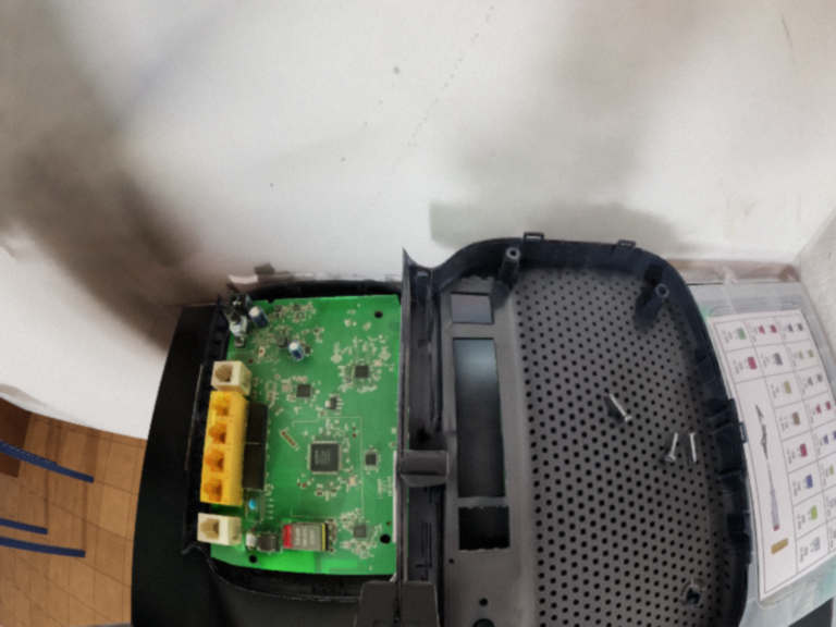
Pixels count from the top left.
How much should the claw move across and up or down to aim at the small beige port socket @ <235, 380>? Use a full sentence. Pointing the fingers straight at the small beige port socket @ <235, 380> calls for a shift of 8.6 cm left and 3.6 cm up.
Project the fingertip-to-small beige port socket @ <235, 380> vector onto the approach axis: how long is it? Use a full sentence. Ignoring sideways offset, the small beige port socket @ <235, 380> is ahead of the fingertips along the tool axis by 8.9 cm.
